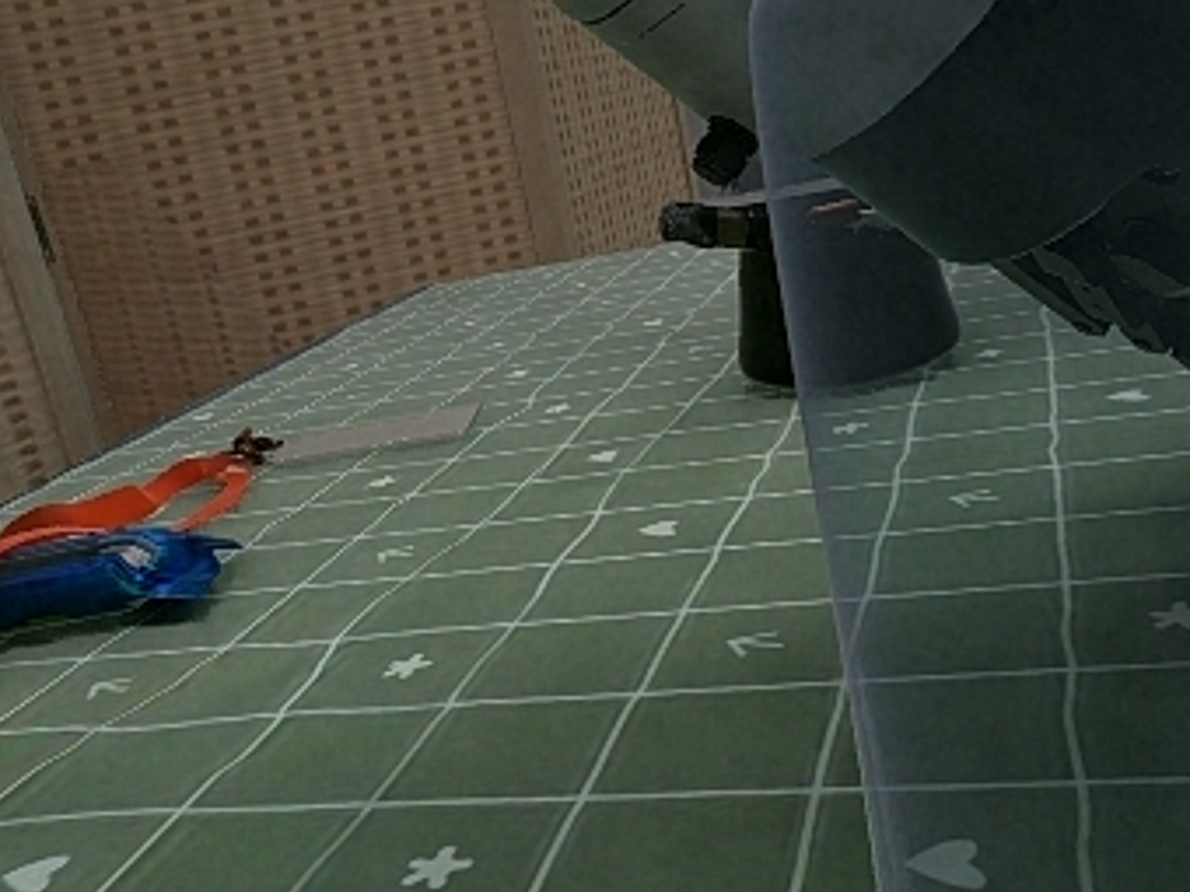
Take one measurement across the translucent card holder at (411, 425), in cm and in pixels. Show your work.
Physical size ~ 12.8 cm
Opposite edges: (207, 460), (482, 408)
Size in the image = sqrt((482 - 207)**2 + (460 - 408)**2) = 280 px
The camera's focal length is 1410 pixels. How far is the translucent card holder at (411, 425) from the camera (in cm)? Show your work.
Depth = focal length * physical size / size in the image = 1410 * 12.8 / 280 = 64.5 cm
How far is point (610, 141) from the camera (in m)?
1.561
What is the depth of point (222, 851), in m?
0.297
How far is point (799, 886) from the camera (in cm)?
24.3
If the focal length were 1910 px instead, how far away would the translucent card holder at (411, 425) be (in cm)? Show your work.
Depth = focal length * physical size / size in the image = 1910 * 12.8 / 280 = 87.3 cm
